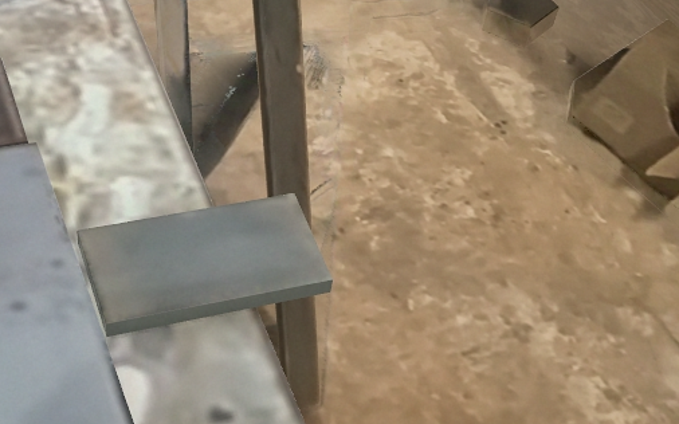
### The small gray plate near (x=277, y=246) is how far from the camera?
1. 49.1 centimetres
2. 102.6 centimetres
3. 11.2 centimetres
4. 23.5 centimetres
4

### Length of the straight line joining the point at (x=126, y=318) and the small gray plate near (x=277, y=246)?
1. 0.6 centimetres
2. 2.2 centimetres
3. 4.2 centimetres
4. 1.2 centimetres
3

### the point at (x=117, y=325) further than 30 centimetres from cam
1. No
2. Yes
1

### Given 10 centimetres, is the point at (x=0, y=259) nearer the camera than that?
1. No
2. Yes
1

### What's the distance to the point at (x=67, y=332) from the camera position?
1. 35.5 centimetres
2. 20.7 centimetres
2

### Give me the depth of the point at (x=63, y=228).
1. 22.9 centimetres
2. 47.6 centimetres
1

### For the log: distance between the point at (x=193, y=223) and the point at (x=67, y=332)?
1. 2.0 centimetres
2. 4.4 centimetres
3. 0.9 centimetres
2

